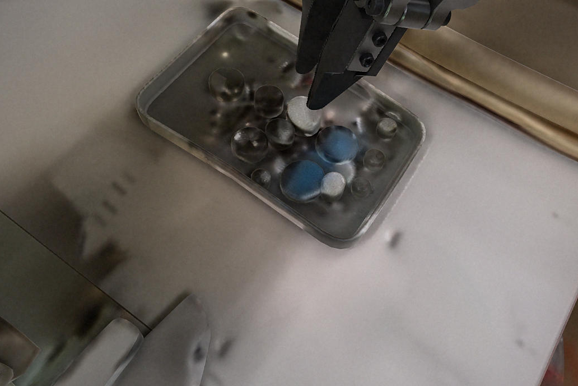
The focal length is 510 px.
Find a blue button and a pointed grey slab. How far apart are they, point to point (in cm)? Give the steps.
Blue button: pixel (298, 173), depth ≈ 23.2 cm
Pointed grey slab: pixel (161, 372), depth ≈ 18.6 cm
Gap in the image plane ≈ 9.0 cm
Depth gap = 23.2 − 18.6 = 4.6 cm
Distance = √(gap in the image plane² + depth gap²) = √(9.0² + 4.6²) = 10.1 cm
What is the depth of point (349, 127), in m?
0.253
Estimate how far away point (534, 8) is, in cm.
26.7
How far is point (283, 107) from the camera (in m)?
0.256
